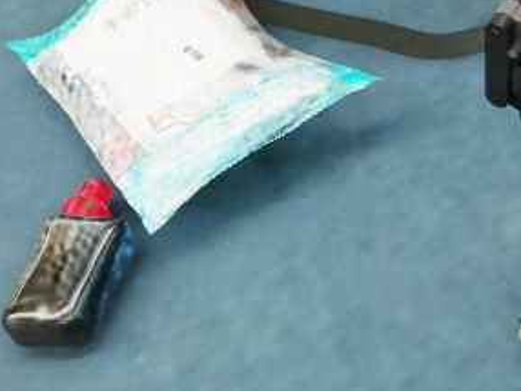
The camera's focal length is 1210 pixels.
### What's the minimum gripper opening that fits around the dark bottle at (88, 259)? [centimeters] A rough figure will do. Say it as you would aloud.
Five centimetres.

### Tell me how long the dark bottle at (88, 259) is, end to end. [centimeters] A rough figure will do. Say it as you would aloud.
Eight centimetres.

